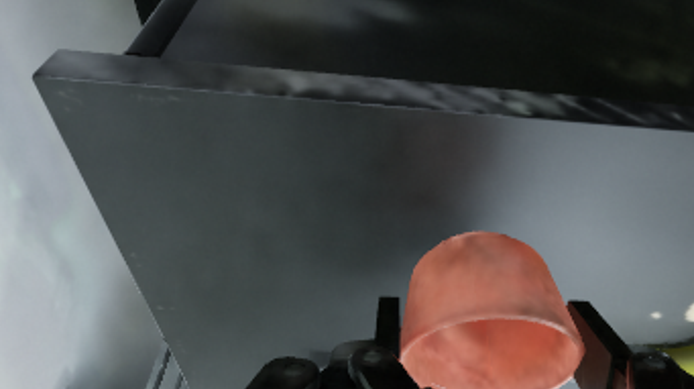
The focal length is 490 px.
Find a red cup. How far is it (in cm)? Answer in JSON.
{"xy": [465, 351], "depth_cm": 18.5}
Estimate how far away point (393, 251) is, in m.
0.217
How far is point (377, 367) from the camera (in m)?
0.115
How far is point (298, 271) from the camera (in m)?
0.227
